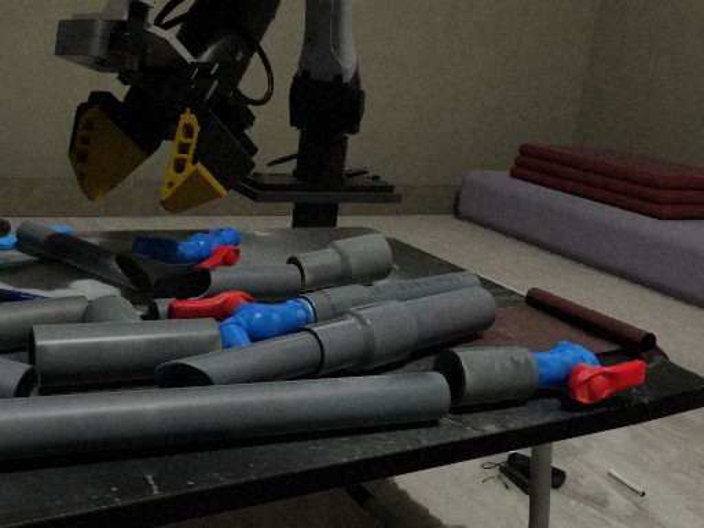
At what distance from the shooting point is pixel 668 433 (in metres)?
1.174

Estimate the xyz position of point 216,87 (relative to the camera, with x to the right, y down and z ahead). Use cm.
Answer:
(-8.9, -11.6, 53.9)

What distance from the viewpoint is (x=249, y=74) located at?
211.2 cm

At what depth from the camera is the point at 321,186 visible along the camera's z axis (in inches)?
40.08

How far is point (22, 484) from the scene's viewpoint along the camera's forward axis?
35.4cm

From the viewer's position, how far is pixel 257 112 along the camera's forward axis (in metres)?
2.154

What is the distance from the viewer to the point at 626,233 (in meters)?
2.002

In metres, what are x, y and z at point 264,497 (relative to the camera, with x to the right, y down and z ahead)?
(-0.041, 0.110, 0.390)

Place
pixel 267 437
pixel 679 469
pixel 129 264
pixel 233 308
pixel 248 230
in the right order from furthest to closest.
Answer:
pixel 679 469, pixel 248 230, pixel 129 264, pixel 233 308, pixel 267 437

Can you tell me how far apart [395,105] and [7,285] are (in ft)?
6.175

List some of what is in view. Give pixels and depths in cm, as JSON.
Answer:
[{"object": "blue elbow tap", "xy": [191, 253], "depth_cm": 68.0}, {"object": "gray pipe", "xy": [117, 422], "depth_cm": 37.5}, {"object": "brown roll", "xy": [627, 336], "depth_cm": 61.8}]

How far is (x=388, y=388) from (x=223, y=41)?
29.3 cm

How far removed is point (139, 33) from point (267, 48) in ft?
5.398

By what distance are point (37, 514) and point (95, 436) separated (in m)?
0.045

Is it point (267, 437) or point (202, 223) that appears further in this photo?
point (202, 223)

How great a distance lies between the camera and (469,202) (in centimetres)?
247.5

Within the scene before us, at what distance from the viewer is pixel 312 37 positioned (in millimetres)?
939

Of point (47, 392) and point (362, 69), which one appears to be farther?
point (362, 69)
